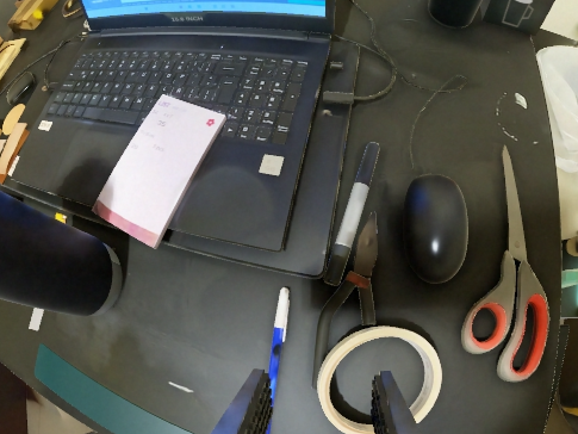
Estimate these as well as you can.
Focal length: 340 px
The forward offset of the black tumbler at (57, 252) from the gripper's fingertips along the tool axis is 7 cm.
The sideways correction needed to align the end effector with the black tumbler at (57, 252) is 20 cm left.
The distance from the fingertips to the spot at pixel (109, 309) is 26 cm.
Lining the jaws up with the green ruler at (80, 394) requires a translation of 24 cm left and 12 cm down.
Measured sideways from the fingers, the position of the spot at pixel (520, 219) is 19 cm right.
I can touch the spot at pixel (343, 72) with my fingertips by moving 2 cm right, 22 cm up and 22 cm forward.
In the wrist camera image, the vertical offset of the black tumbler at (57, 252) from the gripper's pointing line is 4 cm up.
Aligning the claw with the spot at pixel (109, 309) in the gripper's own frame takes 21 cm left and 3 cm down.
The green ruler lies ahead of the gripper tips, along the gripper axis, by 12 cm.
